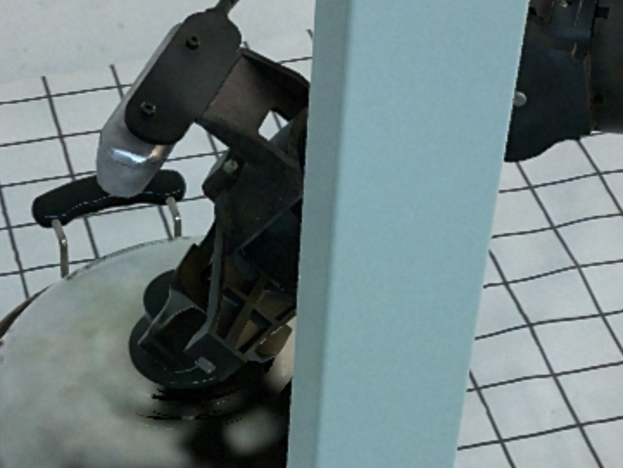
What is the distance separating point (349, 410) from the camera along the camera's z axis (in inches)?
17.00

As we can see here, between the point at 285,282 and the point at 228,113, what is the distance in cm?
7.4

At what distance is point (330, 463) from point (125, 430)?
0.35 meters

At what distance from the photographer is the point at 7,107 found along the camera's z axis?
1203mm

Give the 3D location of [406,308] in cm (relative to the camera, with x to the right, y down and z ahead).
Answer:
(2.2, 1.7, 41.4)

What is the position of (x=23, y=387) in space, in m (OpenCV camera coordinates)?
(-0.129, 0.069, 0.809)

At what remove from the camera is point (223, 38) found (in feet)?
2.37

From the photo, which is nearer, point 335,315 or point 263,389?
point 335,315

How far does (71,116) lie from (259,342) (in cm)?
52.9

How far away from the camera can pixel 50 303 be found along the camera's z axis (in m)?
0.85

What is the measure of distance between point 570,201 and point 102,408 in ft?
1.53

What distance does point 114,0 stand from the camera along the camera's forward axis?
1.21m

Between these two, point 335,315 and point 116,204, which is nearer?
point 335,315

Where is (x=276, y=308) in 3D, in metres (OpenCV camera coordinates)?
(-0.014, 0.030, 0.725)

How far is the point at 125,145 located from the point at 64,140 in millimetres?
521

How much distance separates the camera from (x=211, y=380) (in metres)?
0.79

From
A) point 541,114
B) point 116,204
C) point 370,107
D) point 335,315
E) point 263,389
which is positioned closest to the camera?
point 370,107

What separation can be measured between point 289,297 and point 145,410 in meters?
0.10

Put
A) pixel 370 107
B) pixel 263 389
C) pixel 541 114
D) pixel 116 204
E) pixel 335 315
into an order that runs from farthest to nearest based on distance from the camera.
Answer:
pixel 116 204 > pixel 263 389 > pixel 541 114 > pixel 335 315 > pixel 370 107

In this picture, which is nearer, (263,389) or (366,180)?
(366,180)

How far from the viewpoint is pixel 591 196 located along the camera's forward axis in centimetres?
117.2

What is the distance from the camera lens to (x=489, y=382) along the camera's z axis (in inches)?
41.25

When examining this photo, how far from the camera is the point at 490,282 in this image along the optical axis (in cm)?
111.0
